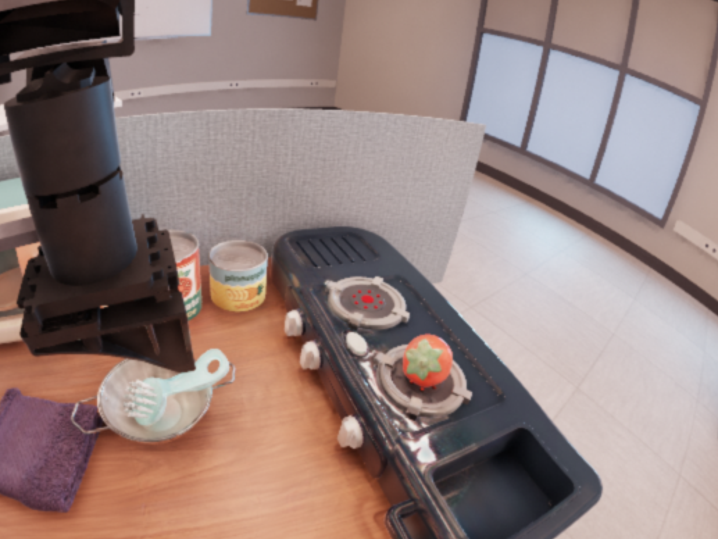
Q: From the viewpoint of this shot, is the dark toy stove at (x=467, y=436) under 9 in away?
(A) No (B) Yes
A: (A) No
Q: From the viewpoint of this shot, is the red toy fruit at (x=424, y=364) under 5.7 in away?
(A) Yes (B) No
A: (B) No
Q: From the viewpoint of this shot, is the mint green brush at (x=159, y=389) under 5 in away?
(A) No (B) Yes
A: (A) No
